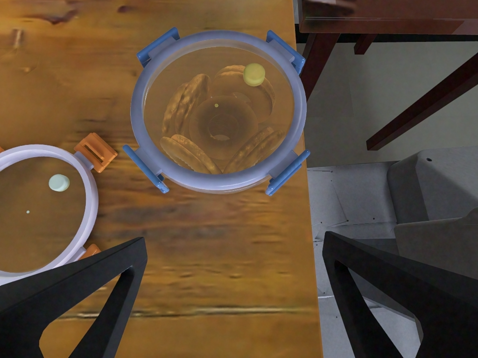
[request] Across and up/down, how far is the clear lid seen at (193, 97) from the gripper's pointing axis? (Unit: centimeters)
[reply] left 2.9; up 6.7
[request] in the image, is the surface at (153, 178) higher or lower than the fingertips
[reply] Higher.
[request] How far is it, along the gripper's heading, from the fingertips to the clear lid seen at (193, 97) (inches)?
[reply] 2.9
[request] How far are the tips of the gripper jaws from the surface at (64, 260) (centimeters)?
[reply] 15.9
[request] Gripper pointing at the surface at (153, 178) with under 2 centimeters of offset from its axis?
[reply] No.
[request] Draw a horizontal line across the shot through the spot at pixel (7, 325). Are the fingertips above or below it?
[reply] Above.
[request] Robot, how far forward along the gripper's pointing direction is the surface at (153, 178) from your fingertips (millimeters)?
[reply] 36
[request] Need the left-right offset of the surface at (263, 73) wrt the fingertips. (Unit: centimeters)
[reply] right 1.9
